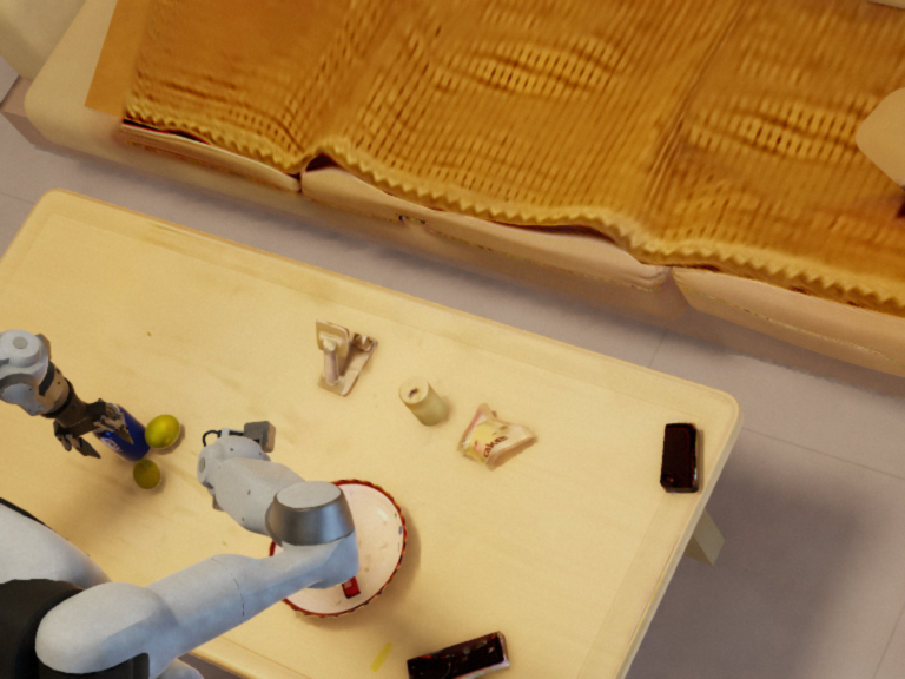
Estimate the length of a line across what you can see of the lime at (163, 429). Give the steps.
Real size ≈ 6.3 cm
Edges: (148, 444), (175, 418)
Apparent size = √((175 - 148)² + (444 - 418)²) = 37 px
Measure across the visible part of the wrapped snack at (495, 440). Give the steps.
Real size ≈ 7.3 cm
Edges: (483, 463), (506, 422)
Apparent size = √((506 - 483)² + (463 - 422)²) = 47 px
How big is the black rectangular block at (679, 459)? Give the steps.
Real size ≈ 11.2 cm
Edges: (679, 421), (679, 493)
Apparent size = 493 - 421 = 72 px
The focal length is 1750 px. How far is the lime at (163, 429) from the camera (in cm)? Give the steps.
Depth = focal length · real size / apparent size = 1750 · 6.3 / 37 = 298.0 cm
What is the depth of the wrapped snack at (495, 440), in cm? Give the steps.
Depth = focal length · real size / apparent size = 1750 · 7.3 / 47 = 271.8 cm
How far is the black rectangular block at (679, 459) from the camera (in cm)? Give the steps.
Depth = focal length · real size / apparent size = 1750 · 11.2 / 72 = 272.2 cm
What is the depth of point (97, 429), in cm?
290.5
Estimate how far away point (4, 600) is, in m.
1.920
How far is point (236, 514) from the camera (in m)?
2.304
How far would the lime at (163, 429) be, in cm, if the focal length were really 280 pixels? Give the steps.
Depth = focal length · real size / apparent size = 280 · 6.3 / 37 = 47.7 cm
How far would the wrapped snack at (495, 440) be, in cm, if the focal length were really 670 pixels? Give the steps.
Depth = focal length · real size / apparent size = 670 · 7.3 / 47 = 104.1 cm
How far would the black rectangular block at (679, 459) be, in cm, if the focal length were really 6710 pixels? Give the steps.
Depth = focal length · real size / apparent size = 6710 · 11.2 / 72 = 1043.8 cm
